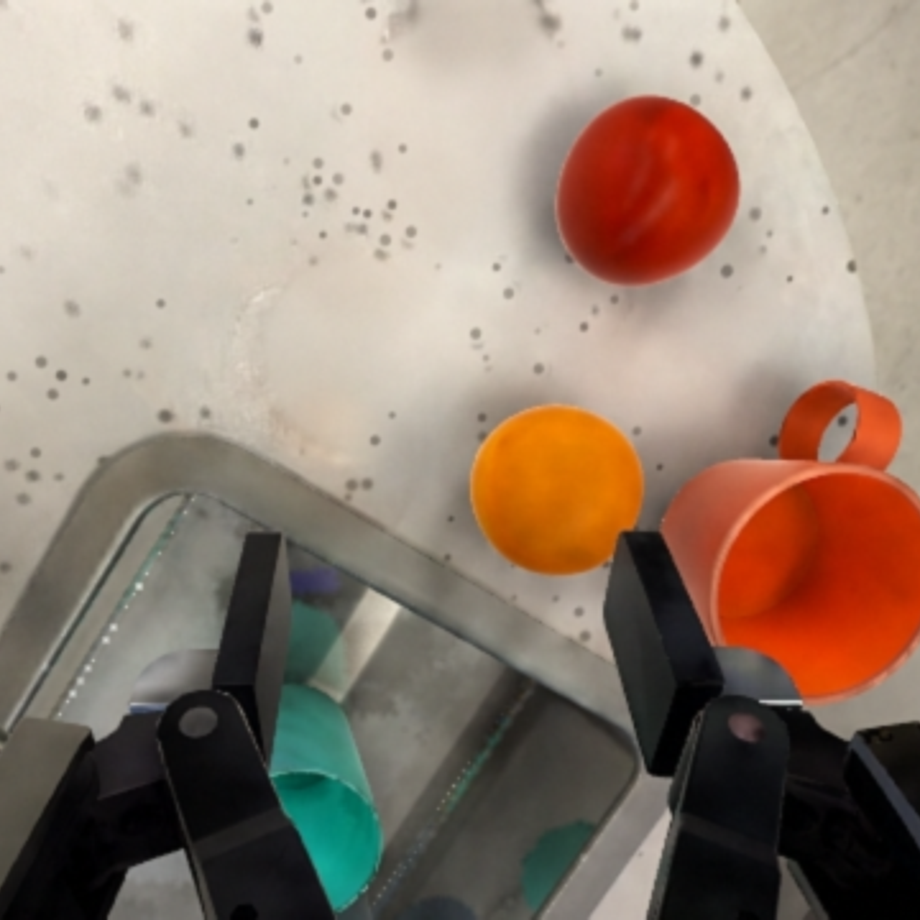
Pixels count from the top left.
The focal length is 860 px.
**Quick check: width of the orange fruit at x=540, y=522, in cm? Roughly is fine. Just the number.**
4

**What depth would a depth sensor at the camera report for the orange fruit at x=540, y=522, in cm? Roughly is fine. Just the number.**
19

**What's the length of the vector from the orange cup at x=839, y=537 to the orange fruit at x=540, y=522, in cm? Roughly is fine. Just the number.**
9

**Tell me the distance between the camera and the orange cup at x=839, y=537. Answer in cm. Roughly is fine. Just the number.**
23

